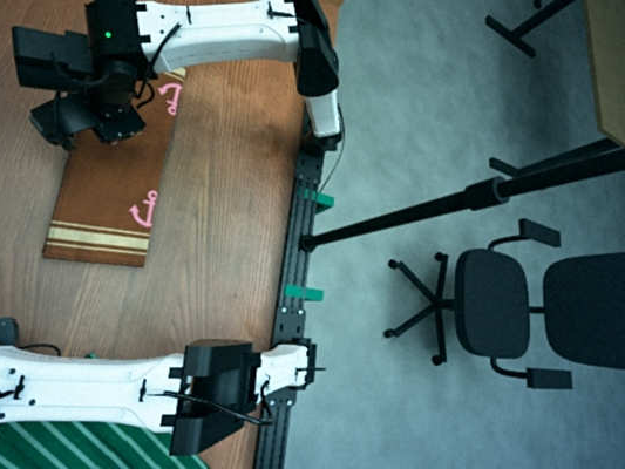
the point at column 334, row 233 or the point at column 556, row 279 nearer to camera -> point at column 334, row 233
what depth is the point at column 85, row 379 at
(in millimetres) Digits only. -> 309
What depth would a depth sensor at the camera report for the point at column 164, row 292 in millimetres? Digits only. -> 700
Looking at this photo, is the point at column 365, row 179 or the point at column 22, row 122 farther from where the picture was taken? -> point at column 365, row 179
Estimate how far the point at column 24, row 149 lies from the point at column 164, row 292 in the physical scene. (in millimetres) Digits only. -> 350
